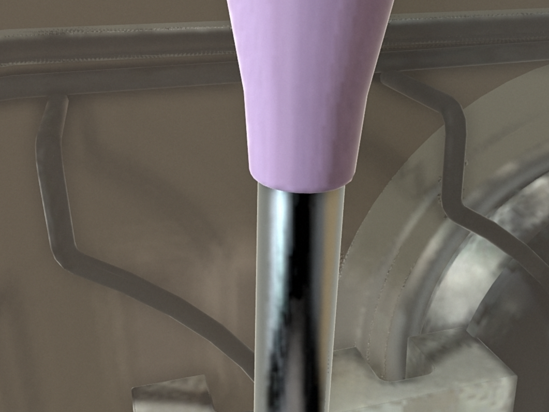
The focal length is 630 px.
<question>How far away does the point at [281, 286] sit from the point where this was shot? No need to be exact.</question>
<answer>Roughly 4 inches</answer>
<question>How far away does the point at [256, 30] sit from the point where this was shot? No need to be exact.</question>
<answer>Roughly 3 inches</answer>
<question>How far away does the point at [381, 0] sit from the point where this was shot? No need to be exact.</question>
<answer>Roughly 3 inches</answer>
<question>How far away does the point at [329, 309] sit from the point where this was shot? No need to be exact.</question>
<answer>Roughly 4 inches</answer>
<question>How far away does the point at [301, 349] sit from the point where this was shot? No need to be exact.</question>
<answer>Roughly 4 inches</answer>
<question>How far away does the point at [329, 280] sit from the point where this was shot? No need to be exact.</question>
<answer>Roughly 4 inches</answer>
